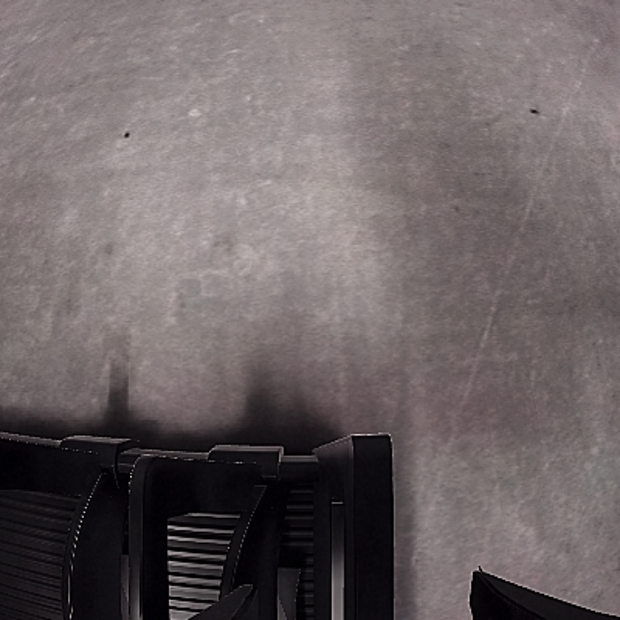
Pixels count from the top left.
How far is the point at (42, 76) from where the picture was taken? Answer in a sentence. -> It's 24.1cm away.
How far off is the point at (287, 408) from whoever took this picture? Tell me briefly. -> Estimated at 17.3cm.
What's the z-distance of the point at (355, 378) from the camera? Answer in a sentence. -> I'd say 17.7cm.
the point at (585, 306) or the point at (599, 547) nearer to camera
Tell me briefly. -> The point at (599, 547), by the look of it.
